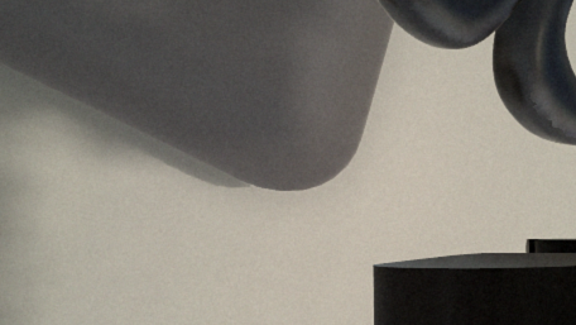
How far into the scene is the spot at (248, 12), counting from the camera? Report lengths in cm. Estimated at 24.6 centimeters.
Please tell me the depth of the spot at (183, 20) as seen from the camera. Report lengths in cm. It's about 23.9 centimeters away.
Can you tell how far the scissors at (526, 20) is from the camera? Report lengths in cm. I'd say 10.3 centimeters.
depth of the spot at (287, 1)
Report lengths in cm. About 25.0 centimeters from the camera.
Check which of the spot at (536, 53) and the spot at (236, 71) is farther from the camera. The spot at (236, 71), I'd say.
